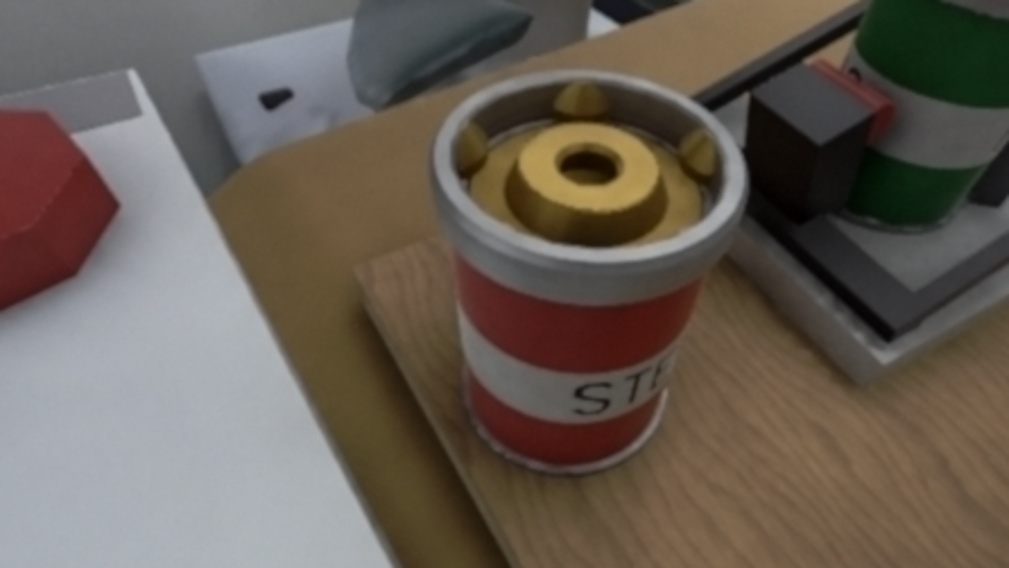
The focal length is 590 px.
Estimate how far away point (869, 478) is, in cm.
14.2
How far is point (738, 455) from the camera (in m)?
0.144
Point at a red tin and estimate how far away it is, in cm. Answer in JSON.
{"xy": [587, 394], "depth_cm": 11.2}
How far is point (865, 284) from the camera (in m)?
0.154
